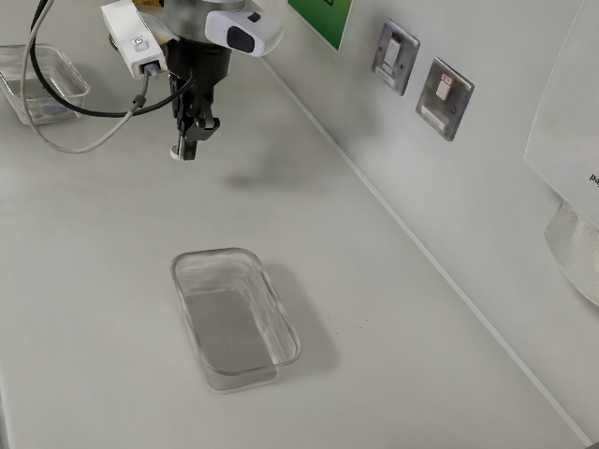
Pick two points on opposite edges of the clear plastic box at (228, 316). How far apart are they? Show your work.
Actual size ≈ 11.0 cm
Edge pixels: (185, 332), (280, 299)
Apparent size = √((280 − 185)² + (332 − 299)²) = 101 px
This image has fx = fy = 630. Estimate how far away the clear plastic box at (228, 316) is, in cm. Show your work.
Depth = focal length × actual size ÷ apparent size = 630 × 11.0 ÷ 101 = 68.6 cm
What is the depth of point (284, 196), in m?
0.952
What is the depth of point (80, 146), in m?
0.934
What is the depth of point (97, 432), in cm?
59.2
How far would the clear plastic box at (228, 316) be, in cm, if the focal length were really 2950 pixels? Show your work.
Depth = focal length × actual size ÷ apparent size = 2950 × 11.0 ÷ 101 = 321.3 cm
